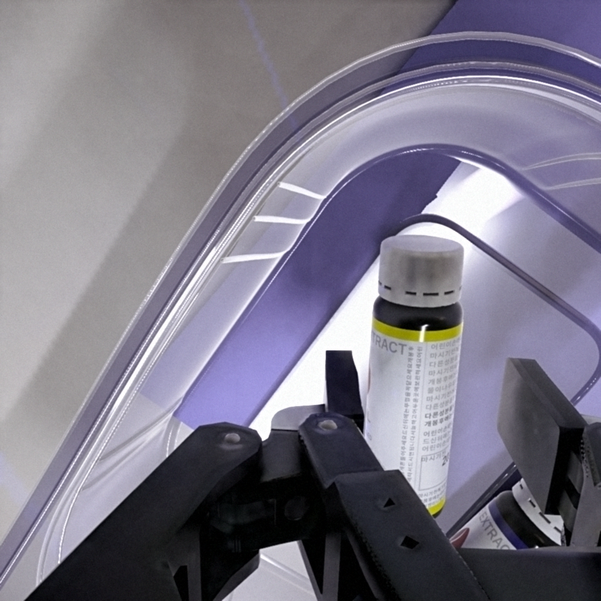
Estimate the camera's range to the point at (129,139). 17.2 cm.
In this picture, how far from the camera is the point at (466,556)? 9.7 cm.
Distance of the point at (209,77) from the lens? 16.7 cm.
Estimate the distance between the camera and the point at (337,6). 16.1 cm.
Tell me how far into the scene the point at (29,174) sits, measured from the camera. 17.6 cm.
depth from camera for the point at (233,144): 17.2 cm.
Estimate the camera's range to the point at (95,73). 16.7 cm.
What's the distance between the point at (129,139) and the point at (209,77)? 2.7 cm.
